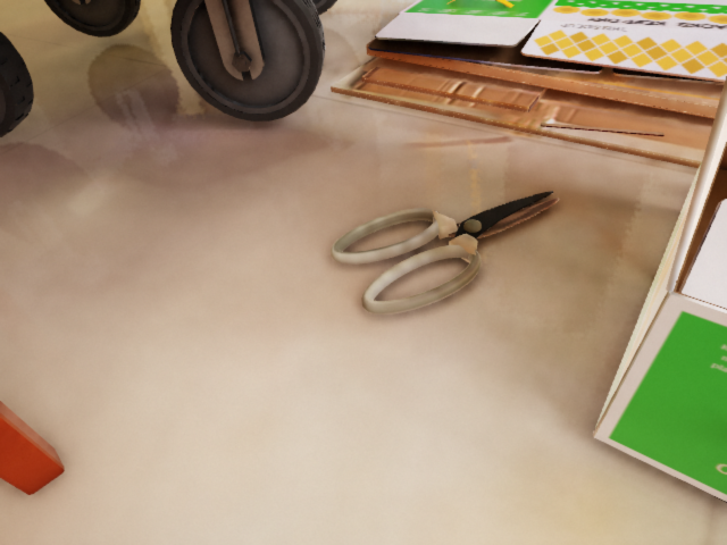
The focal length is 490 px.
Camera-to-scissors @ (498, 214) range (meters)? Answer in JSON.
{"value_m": 0.430}
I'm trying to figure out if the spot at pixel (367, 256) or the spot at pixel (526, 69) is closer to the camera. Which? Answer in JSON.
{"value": "spot at pixel (367, 256)"}
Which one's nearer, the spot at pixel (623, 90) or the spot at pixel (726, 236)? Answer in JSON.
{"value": "spot at pixel (726, 236)"}
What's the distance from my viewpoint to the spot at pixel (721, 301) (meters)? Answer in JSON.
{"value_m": 0.191}
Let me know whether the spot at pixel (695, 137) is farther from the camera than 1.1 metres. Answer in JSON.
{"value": false}
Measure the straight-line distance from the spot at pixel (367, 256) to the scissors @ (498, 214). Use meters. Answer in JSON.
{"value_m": 0.123}
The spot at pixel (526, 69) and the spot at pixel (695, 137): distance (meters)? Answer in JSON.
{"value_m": 0.191}
